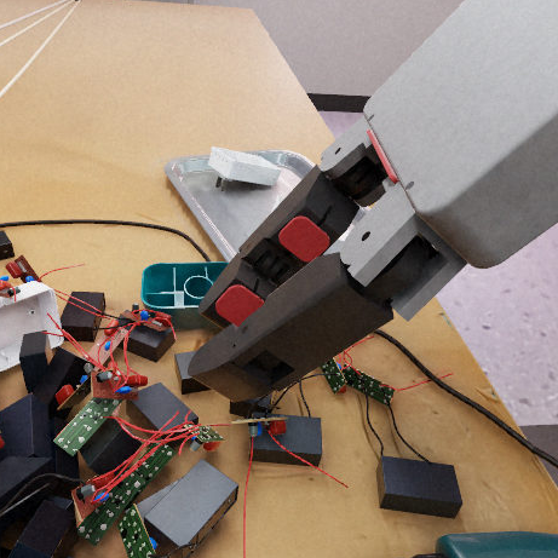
| nearer to lens (the surface at (523, 335) / the black cord at pixel (402, 349)) | the black cord at pixel (402, 349) |
| the black block at pixel (441, 493) observed depth | 12.4 inches |
| sensor-to-surface at (326, 286) distance | 10.3 inches |
| the surface at (15, 358) depth from viewpoint | 15.0 inches |
| camera distance the surface at (268, 185) minus the surface at (384, 356) | 10.1 inches |
| the surface at (189, 82) depth estimate | 43.1 inches |
